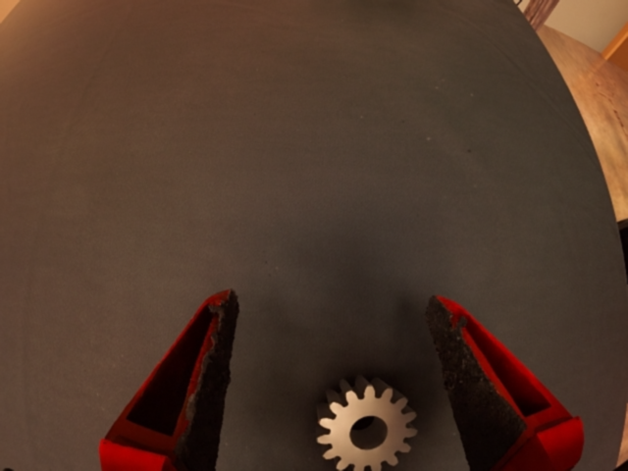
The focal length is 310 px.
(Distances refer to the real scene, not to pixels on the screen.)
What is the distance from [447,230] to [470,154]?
0.056 m

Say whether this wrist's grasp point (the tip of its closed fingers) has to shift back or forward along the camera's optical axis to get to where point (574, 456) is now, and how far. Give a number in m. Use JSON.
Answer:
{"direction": "back", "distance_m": 0.072}

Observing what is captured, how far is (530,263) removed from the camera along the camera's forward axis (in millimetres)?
151

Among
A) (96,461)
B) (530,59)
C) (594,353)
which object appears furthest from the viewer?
(530,59)

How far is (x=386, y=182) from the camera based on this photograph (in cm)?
16.3

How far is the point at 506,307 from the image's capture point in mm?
144

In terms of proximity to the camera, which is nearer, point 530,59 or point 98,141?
point 98,141

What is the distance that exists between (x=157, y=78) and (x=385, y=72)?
0.541 feet

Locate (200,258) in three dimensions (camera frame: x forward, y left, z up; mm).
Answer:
(149, 58, -12)

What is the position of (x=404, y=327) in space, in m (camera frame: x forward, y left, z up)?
(0.141, -0.045, -0.045)

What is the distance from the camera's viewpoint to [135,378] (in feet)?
0.426

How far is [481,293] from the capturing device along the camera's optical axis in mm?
146

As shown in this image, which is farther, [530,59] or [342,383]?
[530,59]

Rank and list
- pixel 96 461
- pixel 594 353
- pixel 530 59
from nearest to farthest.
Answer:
pixel 96 461 → pixel 594 353 → pixel 530 59

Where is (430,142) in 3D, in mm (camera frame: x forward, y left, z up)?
(171, -71, 57)

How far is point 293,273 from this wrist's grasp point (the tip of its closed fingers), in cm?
5.0

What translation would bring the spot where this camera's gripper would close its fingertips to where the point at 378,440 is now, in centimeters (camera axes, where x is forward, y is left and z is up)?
(0.5, -2.0, -6.1)

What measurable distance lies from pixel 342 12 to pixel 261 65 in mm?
95

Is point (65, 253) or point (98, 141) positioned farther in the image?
point (98, 141)

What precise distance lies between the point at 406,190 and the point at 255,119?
98mm

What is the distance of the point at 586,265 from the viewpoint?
5.96 inches

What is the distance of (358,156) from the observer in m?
0.167

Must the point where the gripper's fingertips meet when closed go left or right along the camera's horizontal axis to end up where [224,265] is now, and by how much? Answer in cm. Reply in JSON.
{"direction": "left", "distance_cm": 5.2}

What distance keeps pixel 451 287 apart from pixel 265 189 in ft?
0.366

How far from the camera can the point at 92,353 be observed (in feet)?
0.433

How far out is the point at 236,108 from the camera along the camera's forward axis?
0.576ft

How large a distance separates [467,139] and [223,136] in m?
0.153
